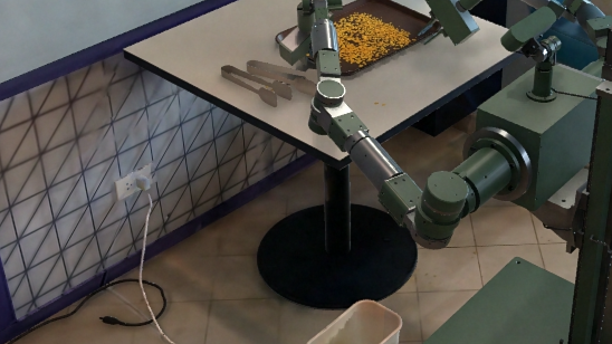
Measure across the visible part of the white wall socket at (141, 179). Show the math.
True span ≈ 13.1 cm
Endpoints: (116, 192), (155, 173)
Apparent span = √((155 - 116)² + (192 - 173)²) = 43 px
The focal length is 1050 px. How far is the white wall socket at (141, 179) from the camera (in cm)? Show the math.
Depth = focal length · true span / apparent span = 1050 · 13.1 / 43 = 319.9 cm
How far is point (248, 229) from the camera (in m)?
3.343
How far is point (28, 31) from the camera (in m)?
2.639
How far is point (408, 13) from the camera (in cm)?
305.1
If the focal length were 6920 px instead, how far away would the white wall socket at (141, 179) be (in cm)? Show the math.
Depth = focal length · true span / apparent span = 6920 · 13.1 / 43 = 2108.2 cm
